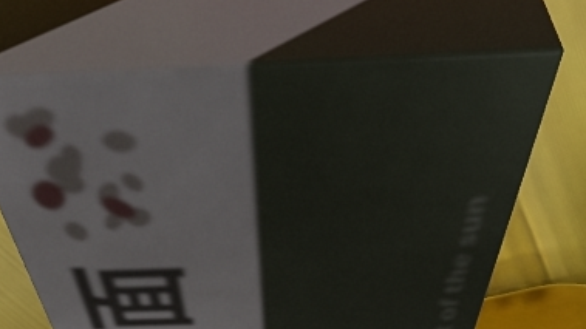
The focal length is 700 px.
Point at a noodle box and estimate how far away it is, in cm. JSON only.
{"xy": [280, 110], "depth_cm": 7.1}
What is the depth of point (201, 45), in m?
0.070
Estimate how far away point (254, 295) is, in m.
0.094
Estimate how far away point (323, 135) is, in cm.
7.3
